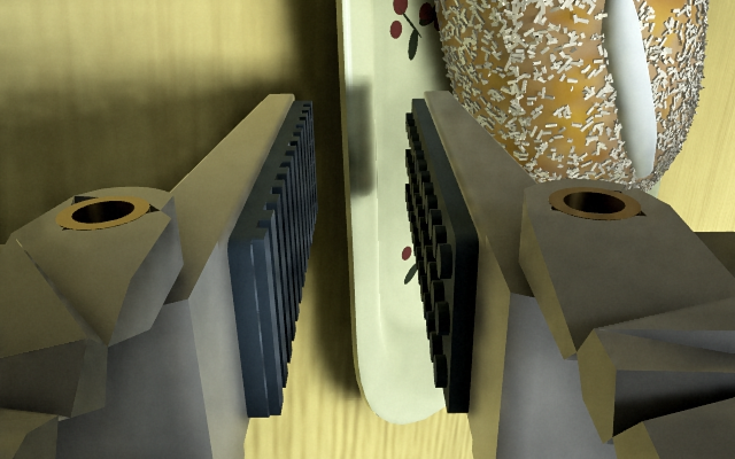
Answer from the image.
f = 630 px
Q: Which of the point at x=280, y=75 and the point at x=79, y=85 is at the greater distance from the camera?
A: The point at x=280, y=75.
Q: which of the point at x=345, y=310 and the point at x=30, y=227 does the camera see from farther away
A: The point at x=345, y=310.
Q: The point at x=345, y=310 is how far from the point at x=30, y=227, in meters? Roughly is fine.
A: 0.11 metres.
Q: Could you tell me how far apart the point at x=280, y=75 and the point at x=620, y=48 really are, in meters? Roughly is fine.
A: 0.06 metres.
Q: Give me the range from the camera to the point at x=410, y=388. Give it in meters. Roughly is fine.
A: 0.15 metres.
